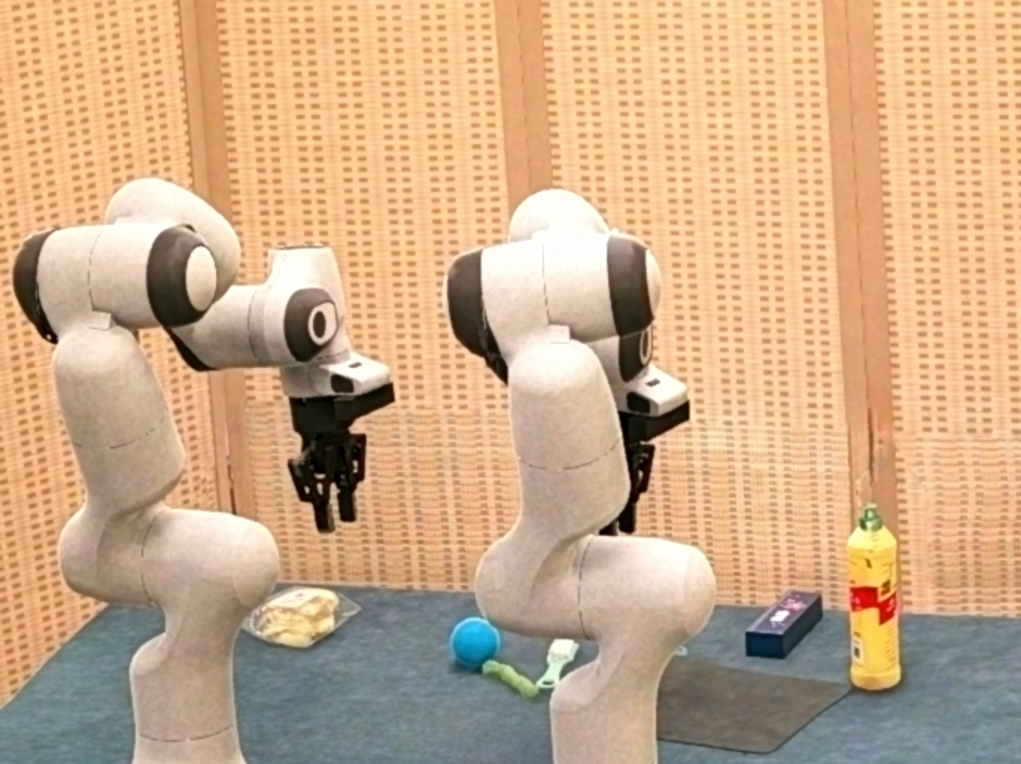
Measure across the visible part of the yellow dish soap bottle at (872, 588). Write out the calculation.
Physical span ≈ 20.4 cm
Endpoints: (870, 531), (876, 689)
Apparent span = √((876 − 870)² + (689 − 531)²) = 158 px
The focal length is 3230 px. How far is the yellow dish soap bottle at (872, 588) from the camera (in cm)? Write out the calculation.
Distance = focal length × physical span / apparent span = 3230 × 20.4 / 158 = 417.0 cm
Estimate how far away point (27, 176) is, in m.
4.33
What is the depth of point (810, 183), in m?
4.38
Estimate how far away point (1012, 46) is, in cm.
425.8
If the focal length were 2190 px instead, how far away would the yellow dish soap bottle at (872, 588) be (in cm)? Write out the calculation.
Distance = focal length × physical span / apparent span = 2190 × 20.4 / 158 = 282.8 cm
